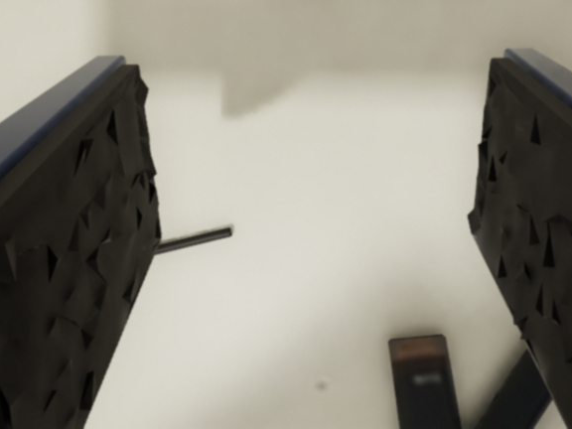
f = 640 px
Q1. The small black pin located at (209, 238) — depth? In cm, please. Reply in plain English.
A1. Looks like 13.0 cm.

Q2. Which is closer to where the photo was taken from, pixel (51, 14) or pixel (25, 109)? Reply in plain English.
A2. Pixel (25, 109), I think.

Q3. From where this photo was taken, how far away is pixel (503, 144)? In cm, please. Reply in plain English.
A3. 7.4 cm or so.

Q4. Distance of pixel (51, 14) relative to the small black pin located at (209, 238)? In cm, please. Reply in plain English.
A4. Estimated: 5.4 cm.

Q5. how far apart pixel (157, 109) and pixel (424, 288)
In cm, please. Reply in plain English.
A5. 6.4 cm or so.

Q6. Please report the distance between the lens and pixel (424, 288). In cm, please. Reply in plain English.
A6. Pixel (424, 288) sits about 13.0 cm away.

Q7. I'm trying to tell which is farther from the camera, pixel (157, 109) or pixel (478, 184). Reply in plain English.
A7. Pixel (157, 109) sits farther back.

Q8. What distance is there between pixel (25, 109) and pixel (503, 144)? In cm, please. Reply in plain English.
A8. It comes to 5.2 cm.

